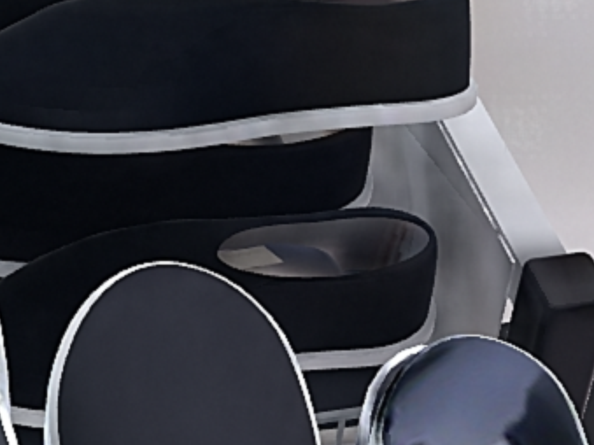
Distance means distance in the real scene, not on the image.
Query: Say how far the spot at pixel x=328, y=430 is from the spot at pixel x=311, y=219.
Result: 111 mm
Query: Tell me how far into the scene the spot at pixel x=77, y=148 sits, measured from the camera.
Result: 994 mm
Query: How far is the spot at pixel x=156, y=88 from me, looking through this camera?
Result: 1002 mm
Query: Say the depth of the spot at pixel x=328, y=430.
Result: 1193 mm
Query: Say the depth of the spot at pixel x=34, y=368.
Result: 1094 mm
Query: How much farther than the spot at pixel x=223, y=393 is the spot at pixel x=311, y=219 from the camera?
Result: 335 mm
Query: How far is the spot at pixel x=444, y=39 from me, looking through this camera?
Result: 1063 mm
